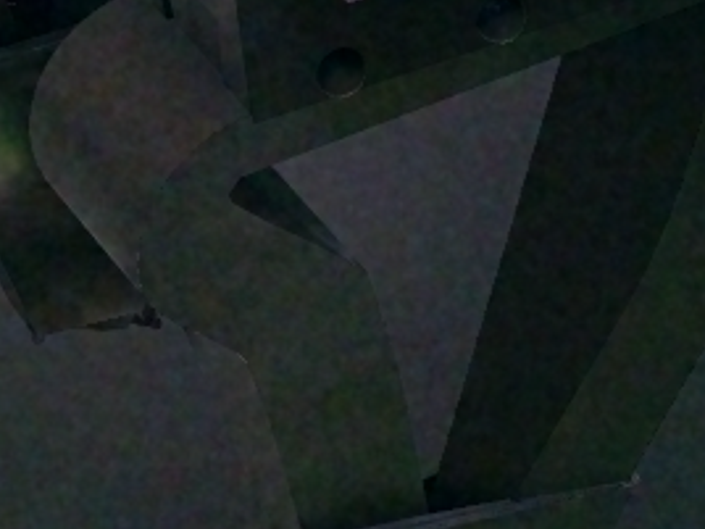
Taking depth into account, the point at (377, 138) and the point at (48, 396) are 3 inches apart.
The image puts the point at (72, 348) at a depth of 26 inches.
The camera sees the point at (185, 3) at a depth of 16 inches.
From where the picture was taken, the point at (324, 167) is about 27 inches away.
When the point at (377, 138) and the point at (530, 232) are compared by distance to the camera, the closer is the point at (530, 232).
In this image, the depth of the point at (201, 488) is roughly 25 inches.
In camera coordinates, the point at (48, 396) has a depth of 25 inches.
